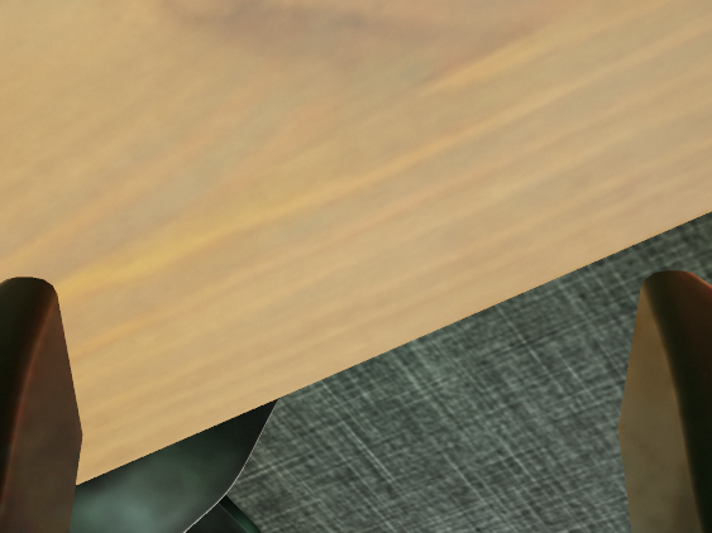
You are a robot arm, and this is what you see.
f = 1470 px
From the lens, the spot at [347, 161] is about 22.9 centimeters away.
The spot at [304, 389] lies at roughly 130.1 centimeters from the camera.
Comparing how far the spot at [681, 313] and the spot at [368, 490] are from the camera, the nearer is the spot at [681, 313].
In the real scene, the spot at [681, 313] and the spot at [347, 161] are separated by 15.0 centimeters, point to point.
